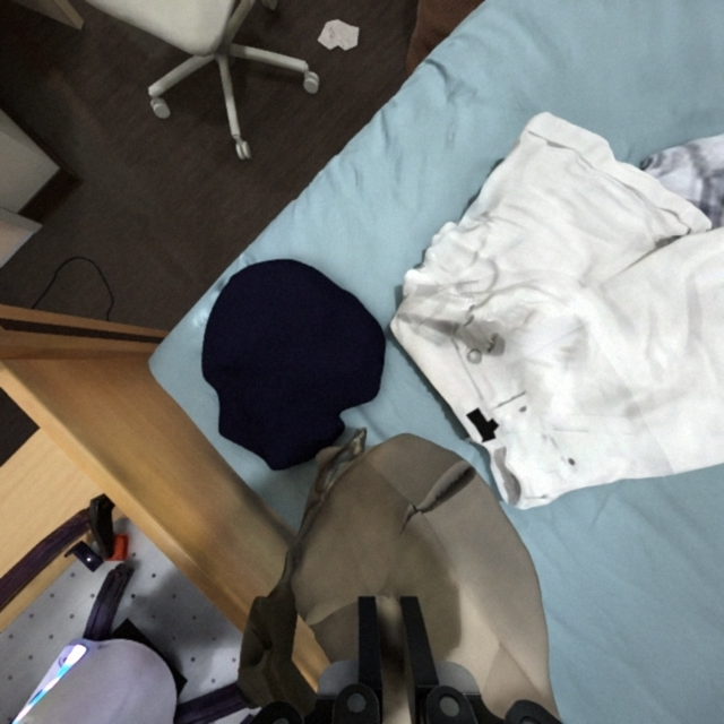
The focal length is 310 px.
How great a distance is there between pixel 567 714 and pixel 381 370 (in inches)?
22.43

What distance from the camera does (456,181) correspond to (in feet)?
1.487

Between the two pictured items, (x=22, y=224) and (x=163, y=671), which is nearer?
(x=163, y=671)

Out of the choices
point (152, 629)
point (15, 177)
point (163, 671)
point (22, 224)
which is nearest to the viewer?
point (163, 671)

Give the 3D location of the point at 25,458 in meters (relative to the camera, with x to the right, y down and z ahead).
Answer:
(-0.482, 0.138, 0.441)

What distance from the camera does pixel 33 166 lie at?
1135mm

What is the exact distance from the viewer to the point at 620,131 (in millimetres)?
466

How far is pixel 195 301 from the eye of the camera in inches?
50.30

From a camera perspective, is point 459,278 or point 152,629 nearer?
point 459,278

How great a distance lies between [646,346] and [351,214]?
1.345 feet

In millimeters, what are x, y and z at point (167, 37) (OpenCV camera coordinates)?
(-548, -915, 870)

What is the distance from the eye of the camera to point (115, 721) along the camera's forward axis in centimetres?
32.9

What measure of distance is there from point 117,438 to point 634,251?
1.991ft

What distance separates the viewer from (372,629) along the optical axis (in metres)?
0.107

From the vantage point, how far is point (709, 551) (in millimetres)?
470

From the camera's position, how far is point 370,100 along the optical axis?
4.133 ft

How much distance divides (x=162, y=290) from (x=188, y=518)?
123.8 cm
